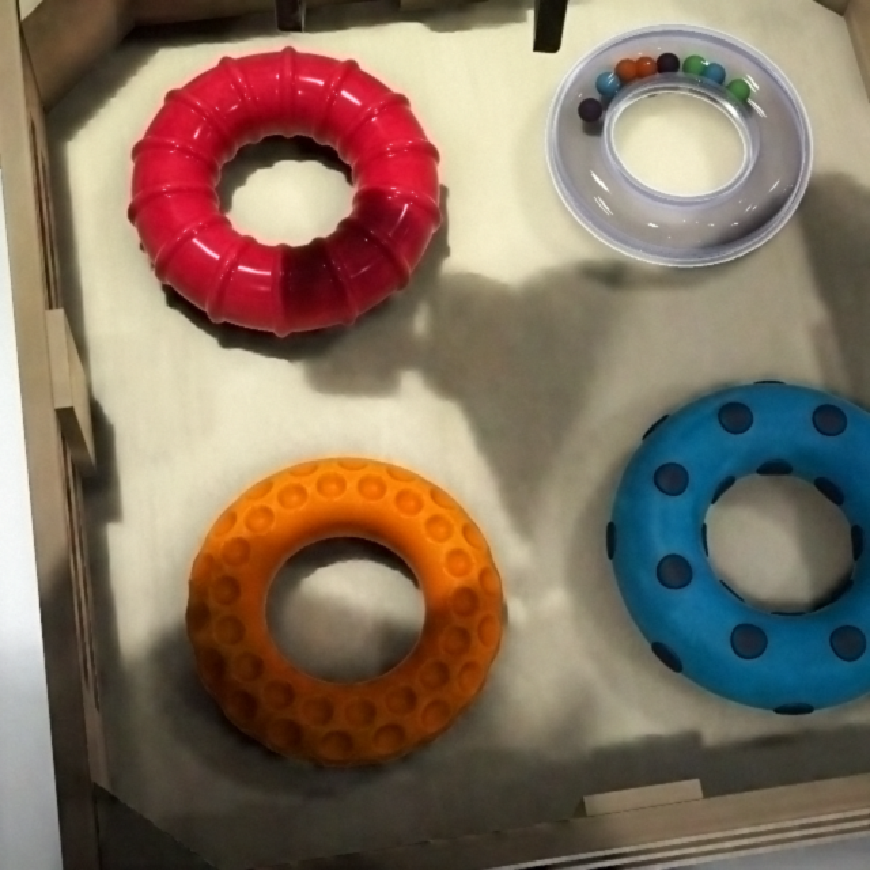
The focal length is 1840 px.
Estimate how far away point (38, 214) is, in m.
0.520
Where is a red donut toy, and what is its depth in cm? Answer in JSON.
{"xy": [381, 166], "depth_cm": 55.4}
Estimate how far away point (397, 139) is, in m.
0.555
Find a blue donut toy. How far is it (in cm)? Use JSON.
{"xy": [729, 657], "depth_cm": 50.1}
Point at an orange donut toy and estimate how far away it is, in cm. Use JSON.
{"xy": [302, 704], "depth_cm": 49.2}
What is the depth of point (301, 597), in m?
0.528
